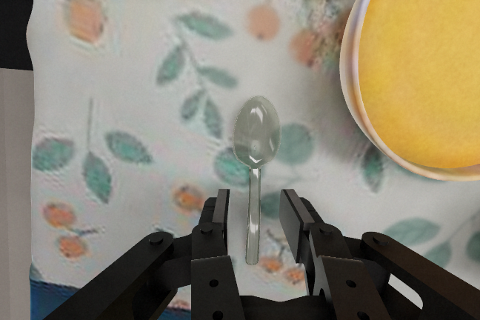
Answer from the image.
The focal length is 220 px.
Input: hand lined up w/ the surface at column 176, row 92 to within 50 millimetres?
Output: No
Input: Relative to my fingertips, how far to the side is the surface at column 451, row 184?
Output: 144 millimetres right
Input: In your own frame, how far and which ways do you need to move to touch the surface at column 95, row 255?
Output: 124 millimetres left, then 61 millimetres down, then 31 millimetres forward
Input: What distance is the surface at column 176, row 92 from the camera at?
Output: 137 millimetres
Input: fingertips to the surface at column 451, row 184, forward component along the gripper's pointing direction only?
Output: 32 millimetres
